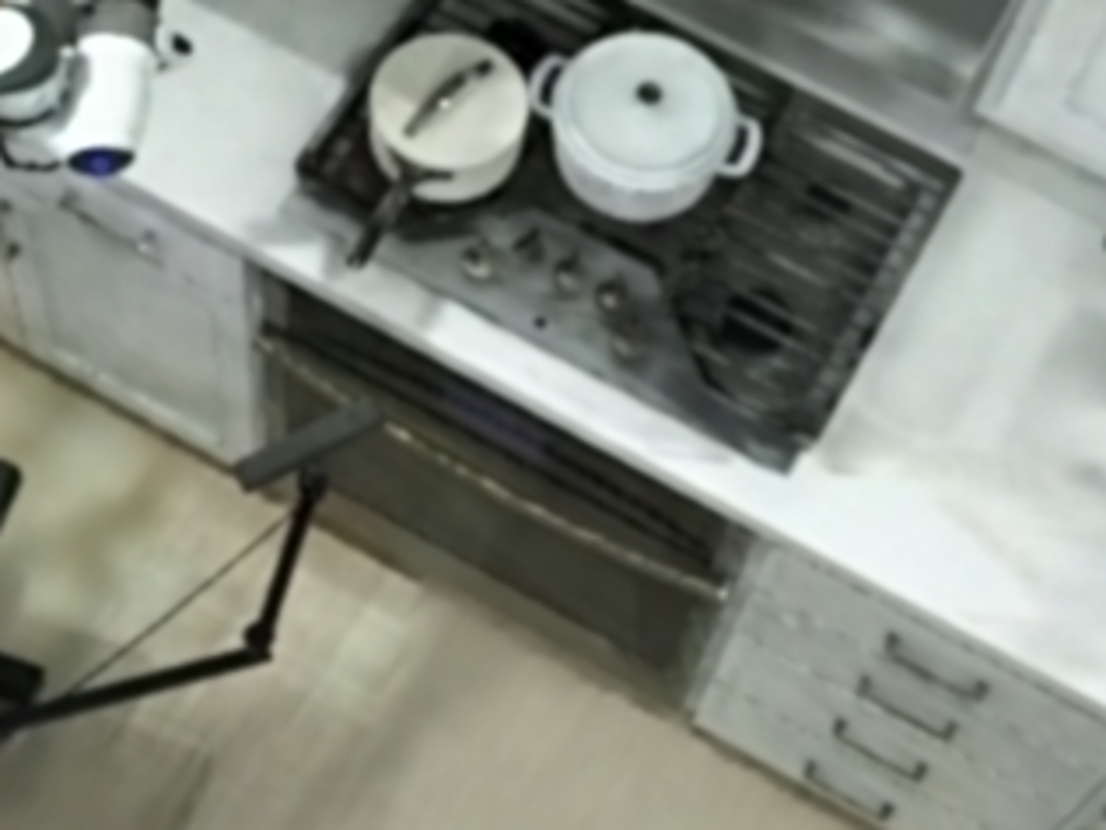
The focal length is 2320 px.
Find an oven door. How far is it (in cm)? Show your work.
Location: (596, 555)
Endpoints: (266, 405), (709, 644)
Size in pixels = sqrt((709 - 266)^2 + (644 - 405)^2) = 503 px
True size: about 75.4 cm
Distance from the camera = focal length * true size / size in pixels = 2320 * 75.4 / 503 = 347.8 cm
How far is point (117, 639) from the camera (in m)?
3.772
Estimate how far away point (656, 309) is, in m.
3.061
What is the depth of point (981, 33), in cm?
225.6
